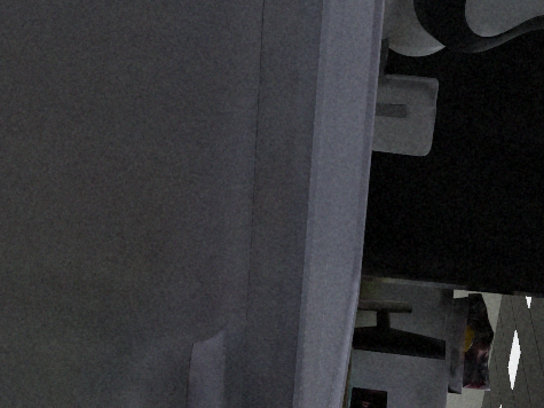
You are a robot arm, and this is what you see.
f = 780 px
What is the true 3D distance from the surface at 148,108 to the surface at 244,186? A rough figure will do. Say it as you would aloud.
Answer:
two centimetres
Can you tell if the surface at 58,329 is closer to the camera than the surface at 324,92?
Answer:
no
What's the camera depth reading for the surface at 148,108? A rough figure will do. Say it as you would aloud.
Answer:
fourteen centimetres
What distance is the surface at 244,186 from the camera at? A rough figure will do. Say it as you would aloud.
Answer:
fifteen centimetres
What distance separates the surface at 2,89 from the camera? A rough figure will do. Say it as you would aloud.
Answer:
fifteen centimetres
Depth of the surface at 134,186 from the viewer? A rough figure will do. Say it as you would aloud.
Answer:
fifteen centimetres
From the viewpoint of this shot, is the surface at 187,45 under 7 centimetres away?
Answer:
no
